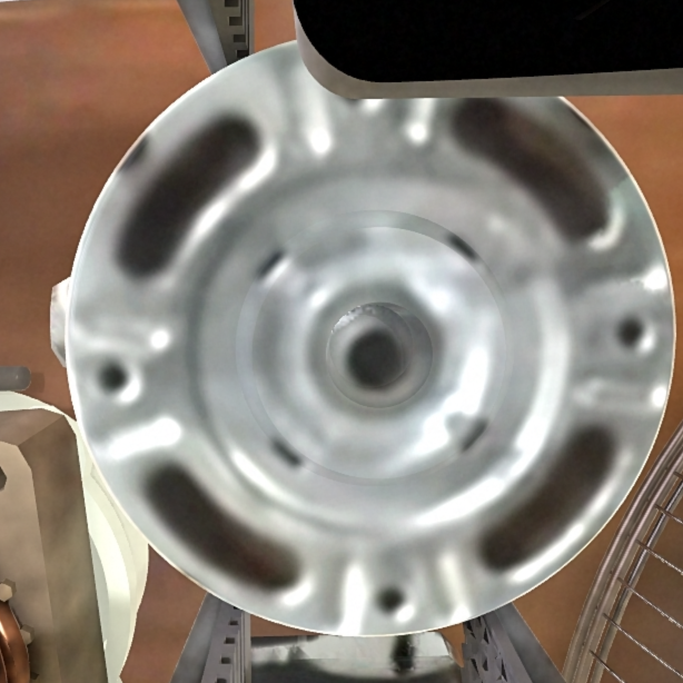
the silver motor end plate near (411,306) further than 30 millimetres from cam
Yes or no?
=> yes
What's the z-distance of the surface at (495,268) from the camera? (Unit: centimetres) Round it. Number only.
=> 8
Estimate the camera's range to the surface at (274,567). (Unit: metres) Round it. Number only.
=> 0.08
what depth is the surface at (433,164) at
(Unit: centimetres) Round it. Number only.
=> 8
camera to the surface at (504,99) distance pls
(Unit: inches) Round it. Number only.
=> 3
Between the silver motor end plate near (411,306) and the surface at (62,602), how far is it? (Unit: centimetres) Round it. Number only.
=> 10
